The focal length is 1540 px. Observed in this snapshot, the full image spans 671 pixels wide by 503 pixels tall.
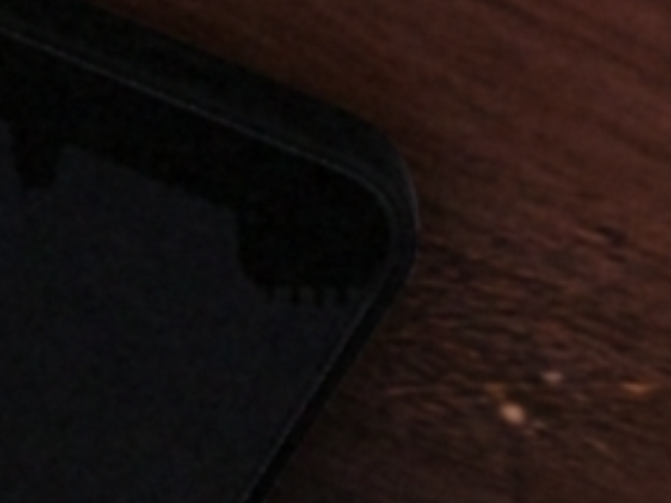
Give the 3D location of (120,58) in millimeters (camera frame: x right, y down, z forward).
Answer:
(-25, -23, 179)

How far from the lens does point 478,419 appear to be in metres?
0.228

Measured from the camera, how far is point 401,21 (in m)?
0.192

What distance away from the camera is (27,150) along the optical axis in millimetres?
187

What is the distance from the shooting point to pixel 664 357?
22.2 cm

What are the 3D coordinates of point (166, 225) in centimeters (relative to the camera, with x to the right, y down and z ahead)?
(-2.1, -0.3, 19.4)

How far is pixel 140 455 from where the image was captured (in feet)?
0.709

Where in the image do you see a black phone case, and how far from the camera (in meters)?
[385, 168], 0.190 meters

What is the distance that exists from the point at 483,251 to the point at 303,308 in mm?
27

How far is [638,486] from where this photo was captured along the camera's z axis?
0.236 meters

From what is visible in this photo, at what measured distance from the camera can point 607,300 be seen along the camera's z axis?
0.710ft

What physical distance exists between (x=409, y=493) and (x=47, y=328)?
0.214 feet

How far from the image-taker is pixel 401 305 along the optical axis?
216 mm
